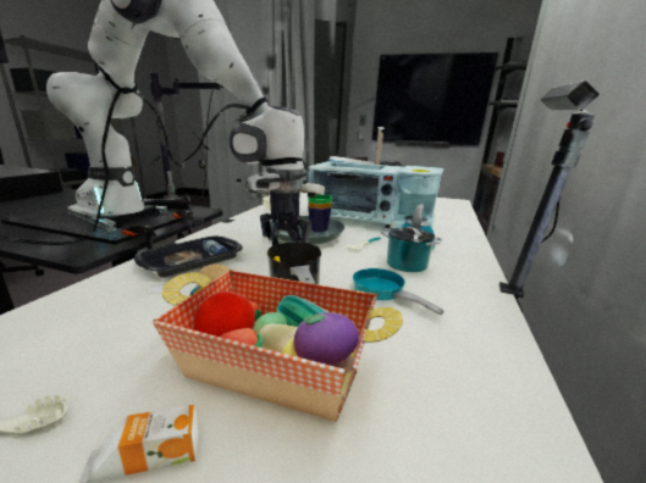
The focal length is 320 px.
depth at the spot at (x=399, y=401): 16.4 in.
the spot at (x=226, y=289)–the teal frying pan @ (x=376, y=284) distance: 13.6 in.
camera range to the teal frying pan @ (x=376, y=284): 28.8 in.
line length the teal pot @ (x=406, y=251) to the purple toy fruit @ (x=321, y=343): 19.0 in.
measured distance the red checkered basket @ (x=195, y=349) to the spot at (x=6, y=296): 66.0 in.
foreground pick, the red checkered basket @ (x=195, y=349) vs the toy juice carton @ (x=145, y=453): The toy juice carton.
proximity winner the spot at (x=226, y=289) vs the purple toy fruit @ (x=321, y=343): The purple toy fruit @ (x=321, y=343).
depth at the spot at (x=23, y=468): 12.2 in.
